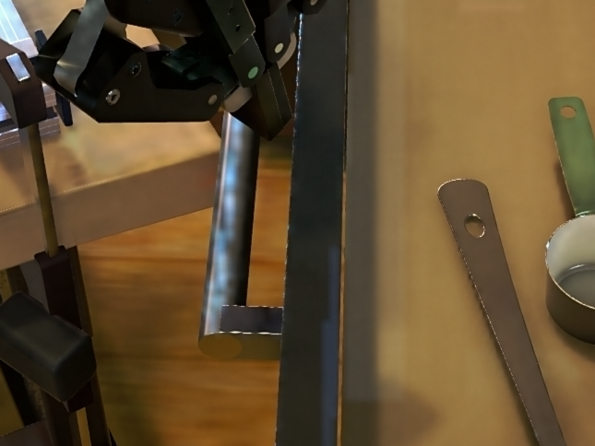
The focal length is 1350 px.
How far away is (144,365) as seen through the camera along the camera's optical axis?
1.492m

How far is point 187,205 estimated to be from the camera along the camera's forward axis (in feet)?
2.280

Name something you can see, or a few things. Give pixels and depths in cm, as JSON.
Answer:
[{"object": "metal utensil", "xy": [462, 200], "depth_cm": 64.7}]

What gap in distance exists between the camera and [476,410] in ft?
1.880

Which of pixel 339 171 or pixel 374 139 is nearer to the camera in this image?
pixel 339 171

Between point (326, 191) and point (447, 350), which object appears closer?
point (326, 191)

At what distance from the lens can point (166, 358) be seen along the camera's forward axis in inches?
58.94

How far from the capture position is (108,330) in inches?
59.96

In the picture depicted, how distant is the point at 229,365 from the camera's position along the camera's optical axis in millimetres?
1491

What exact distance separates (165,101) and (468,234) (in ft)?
0.851

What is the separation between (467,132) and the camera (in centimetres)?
68.2

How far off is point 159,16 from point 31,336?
34.4 centimetres

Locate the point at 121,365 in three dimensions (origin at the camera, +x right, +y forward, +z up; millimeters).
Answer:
(-193, 1492, -156)

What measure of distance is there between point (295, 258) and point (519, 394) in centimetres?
14.7

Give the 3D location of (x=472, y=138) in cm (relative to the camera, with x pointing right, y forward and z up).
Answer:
(8.8, 67.9, 4.3)

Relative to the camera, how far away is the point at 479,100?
697mm

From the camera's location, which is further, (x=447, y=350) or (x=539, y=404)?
(x=447, y=350)

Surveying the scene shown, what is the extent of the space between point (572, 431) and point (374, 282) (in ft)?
0.370
